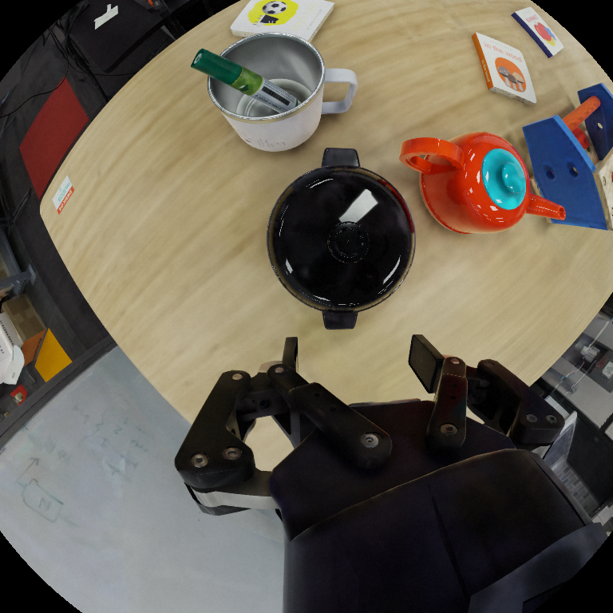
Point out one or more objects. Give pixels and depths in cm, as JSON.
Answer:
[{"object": "green marker", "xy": [279, 100], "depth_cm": 17.2}, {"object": "white book", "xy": [492, 78], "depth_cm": 18.1}, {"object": "pot", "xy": [348, 153], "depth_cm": 19.1}, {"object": "red teapot", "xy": [452, 168], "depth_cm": 17.9}]

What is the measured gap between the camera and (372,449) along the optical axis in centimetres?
6.3

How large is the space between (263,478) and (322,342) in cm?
23.7

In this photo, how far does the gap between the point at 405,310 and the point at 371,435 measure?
0.244 metres

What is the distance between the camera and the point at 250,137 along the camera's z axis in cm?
19.2

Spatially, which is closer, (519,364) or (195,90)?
(195,90)

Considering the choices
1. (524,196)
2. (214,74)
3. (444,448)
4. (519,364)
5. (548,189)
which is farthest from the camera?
(519,364)

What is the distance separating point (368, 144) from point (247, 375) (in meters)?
0.255

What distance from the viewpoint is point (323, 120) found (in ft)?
0.745

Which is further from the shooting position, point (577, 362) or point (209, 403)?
point (577, 362)

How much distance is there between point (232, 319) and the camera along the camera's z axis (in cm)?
29.4

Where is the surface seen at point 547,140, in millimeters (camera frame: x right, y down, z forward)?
(274, -189, 163)

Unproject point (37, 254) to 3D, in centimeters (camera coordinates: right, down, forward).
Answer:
(-173.1, -33.7, 102.3)

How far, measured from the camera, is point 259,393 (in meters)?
0.107

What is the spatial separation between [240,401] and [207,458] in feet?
0.141

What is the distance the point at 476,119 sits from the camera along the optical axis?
0.216m

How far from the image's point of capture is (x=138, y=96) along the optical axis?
206 mm

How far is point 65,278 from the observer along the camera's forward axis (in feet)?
3.539
